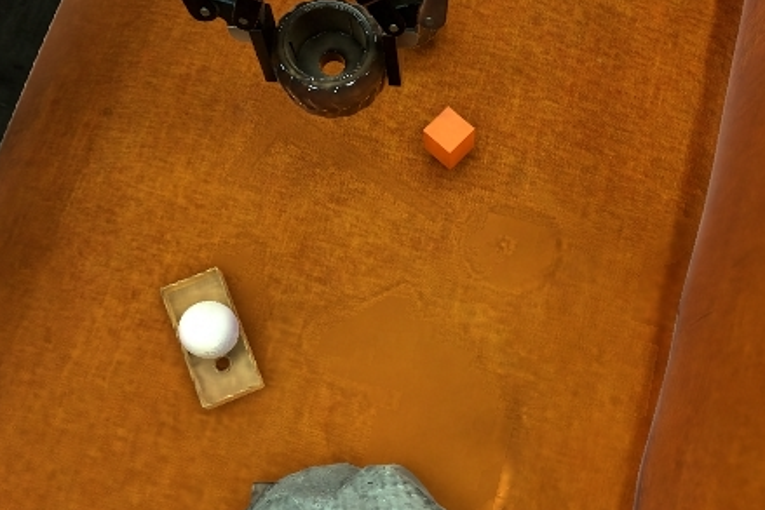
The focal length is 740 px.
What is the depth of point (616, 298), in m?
0.509
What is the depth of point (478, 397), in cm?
48.4
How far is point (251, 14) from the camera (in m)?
0.365
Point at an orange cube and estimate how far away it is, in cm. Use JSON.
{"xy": [450, 126], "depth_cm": 50.2}
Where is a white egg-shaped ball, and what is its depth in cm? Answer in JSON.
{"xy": [197, 328], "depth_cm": 45.0}
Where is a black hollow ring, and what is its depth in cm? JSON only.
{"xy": [321, 37], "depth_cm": 41.6}
